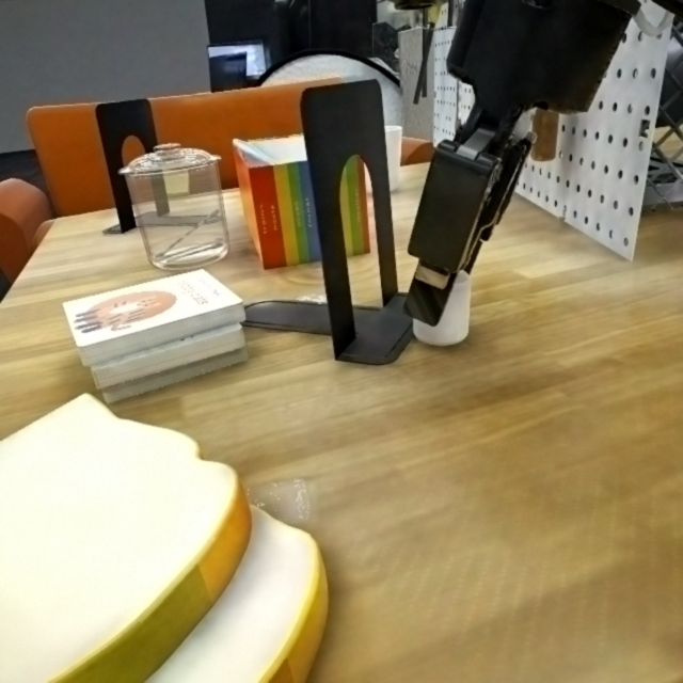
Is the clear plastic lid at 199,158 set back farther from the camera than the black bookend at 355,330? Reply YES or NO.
YES
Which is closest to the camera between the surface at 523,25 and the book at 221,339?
surface at 523,25
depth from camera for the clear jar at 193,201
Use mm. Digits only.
527
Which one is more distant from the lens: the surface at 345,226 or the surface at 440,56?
surface at 440,56
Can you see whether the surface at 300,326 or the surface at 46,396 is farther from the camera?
surface at 300,326
